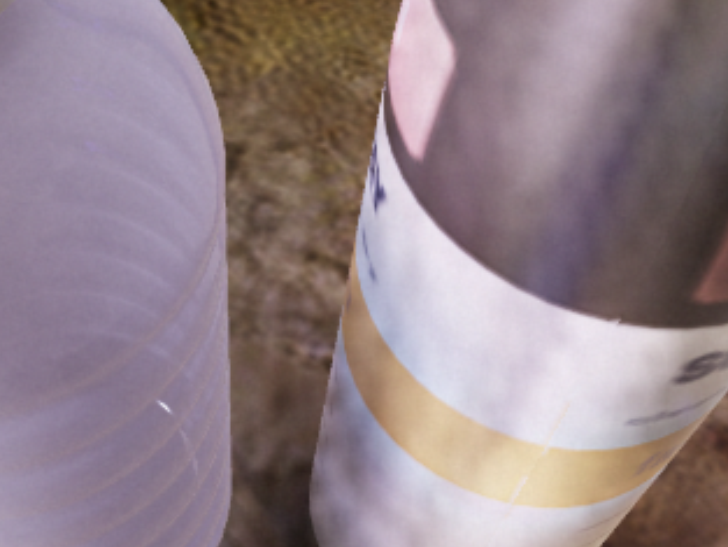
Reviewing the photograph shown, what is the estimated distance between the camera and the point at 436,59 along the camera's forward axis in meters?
0.11

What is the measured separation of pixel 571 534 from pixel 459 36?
3.49 inches

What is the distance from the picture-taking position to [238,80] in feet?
0.93

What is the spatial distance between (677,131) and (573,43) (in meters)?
0.01

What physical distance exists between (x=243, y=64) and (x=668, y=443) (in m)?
0.17

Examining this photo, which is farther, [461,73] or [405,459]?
[405,459]

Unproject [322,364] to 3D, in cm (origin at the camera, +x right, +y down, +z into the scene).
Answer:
(-0.9, 1.9, 24.4)

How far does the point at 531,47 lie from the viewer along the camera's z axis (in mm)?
95

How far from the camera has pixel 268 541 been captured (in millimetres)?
222

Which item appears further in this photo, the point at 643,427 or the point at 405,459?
the point at 405,459

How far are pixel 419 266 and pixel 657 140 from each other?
0.122 ft

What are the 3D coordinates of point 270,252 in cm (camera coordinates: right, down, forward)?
(-2.1, -0.5, 25.8)

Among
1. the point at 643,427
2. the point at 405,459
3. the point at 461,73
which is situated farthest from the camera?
the point at 405,459

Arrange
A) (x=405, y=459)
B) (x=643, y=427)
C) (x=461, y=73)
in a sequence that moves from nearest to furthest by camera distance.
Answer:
(x=461, y=73), (x=643, y=427), (x=405, y=459)

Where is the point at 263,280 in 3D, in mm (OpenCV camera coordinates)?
(-22, 2, 253)

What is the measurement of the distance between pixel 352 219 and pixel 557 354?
14.6 centimetres

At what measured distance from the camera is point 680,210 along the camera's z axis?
100 millimetres

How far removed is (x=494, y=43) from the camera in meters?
0.10

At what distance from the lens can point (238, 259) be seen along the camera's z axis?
0.839 feet

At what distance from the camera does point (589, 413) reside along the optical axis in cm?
13.1

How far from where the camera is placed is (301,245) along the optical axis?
10.21 inches
